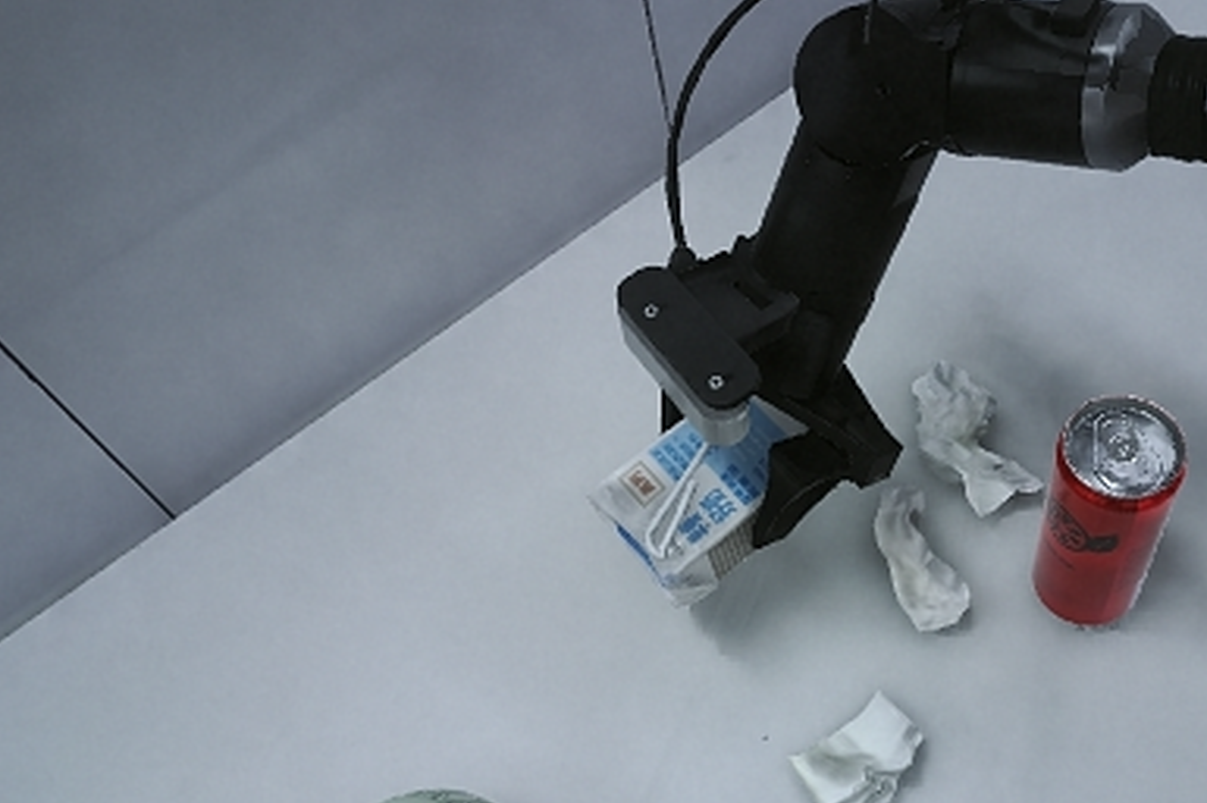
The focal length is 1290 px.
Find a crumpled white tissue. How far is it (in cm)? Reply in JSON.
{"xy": [957, 415], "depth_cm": 73.2}
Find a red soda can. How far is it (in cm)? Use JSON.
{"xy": [1120, 528], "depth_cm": 58.4}
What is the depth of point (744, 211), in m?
0.866
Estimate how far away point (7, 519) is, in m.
0.722
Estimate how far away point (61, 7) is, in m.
0.558
